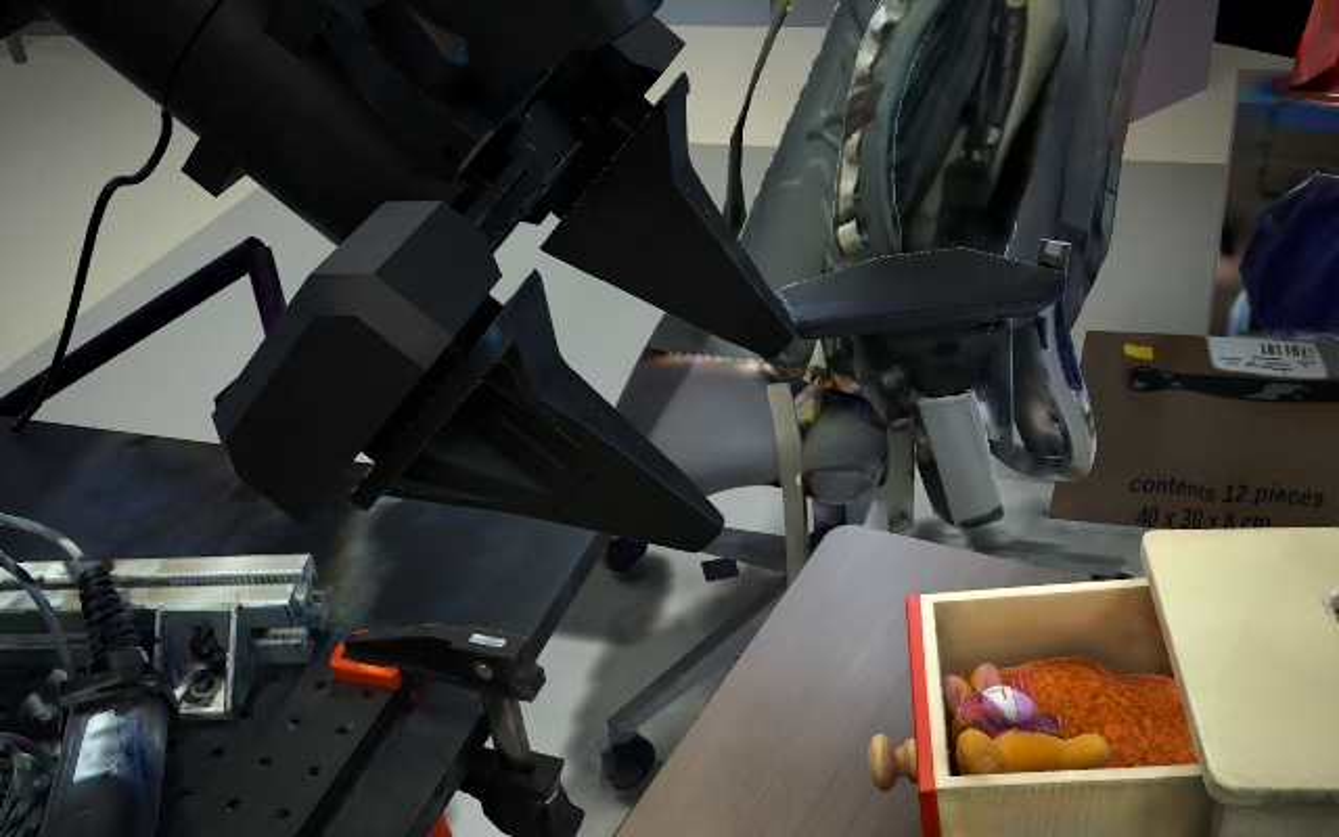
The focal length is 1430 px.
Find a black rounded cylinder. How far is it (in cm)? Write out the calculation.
Pixel: (82, 798)
Edge pixels: (58, 699), (179, 715)
Size in pixels = √((179 - 58)² + (715 - 699)²) = 122 px
True size ≈ 5.3 cm
Distance from the camera = focal length × true size / size in pixels = 1430 × 5.3 / 122 = 62.1 cm
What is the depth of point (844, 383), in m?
1.41
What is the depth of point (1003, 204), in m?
1.31
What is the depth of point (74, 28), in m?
0.32
